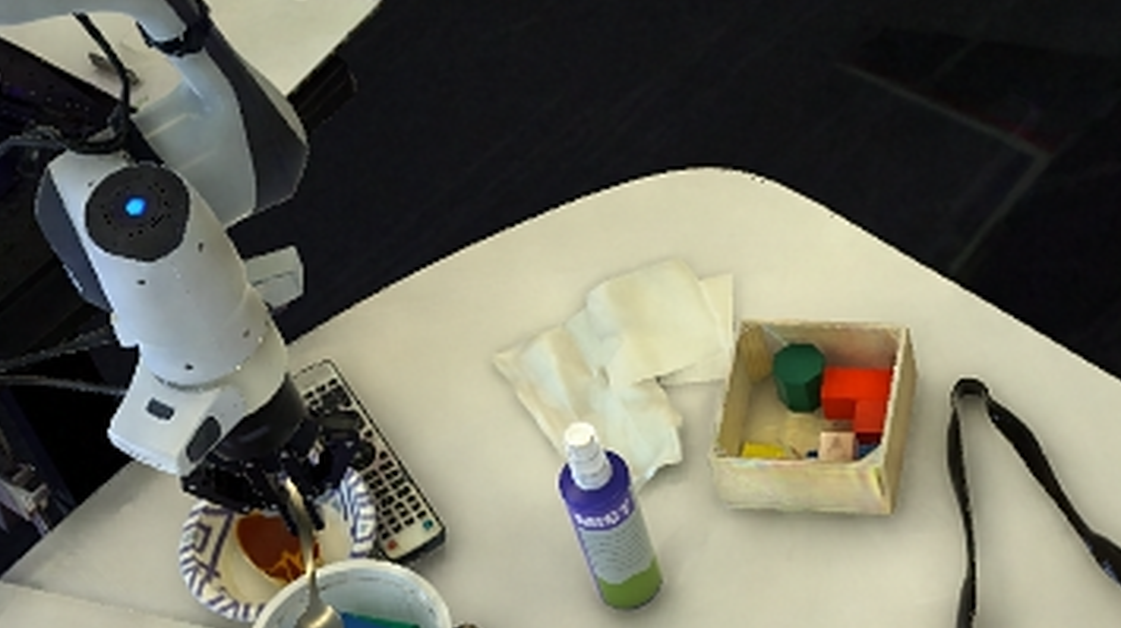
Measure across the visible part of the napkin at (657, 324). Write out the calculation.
Actual span ≈ 10.7 cm
Edges: (597, 333), (732, 314)
Span in pixels = √((732 - 597)² + (333 - 314)²) = 136 px
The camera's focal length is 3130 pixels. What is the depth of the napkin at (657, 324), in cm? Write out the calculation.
Distance = focal length · actual span / span in pixels = 3130 · 10.7 / 136 = 246.3 cm
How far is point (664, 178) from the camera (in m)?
2.558
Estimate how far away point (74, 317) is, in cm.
237.6
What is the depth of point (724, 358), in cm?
243.5
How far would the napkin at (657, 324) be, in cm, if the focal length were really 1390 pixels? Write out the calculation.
Distance = focal length · actual span / span in pixels = 1390 · 10.7 / 136 = 109.4 cm
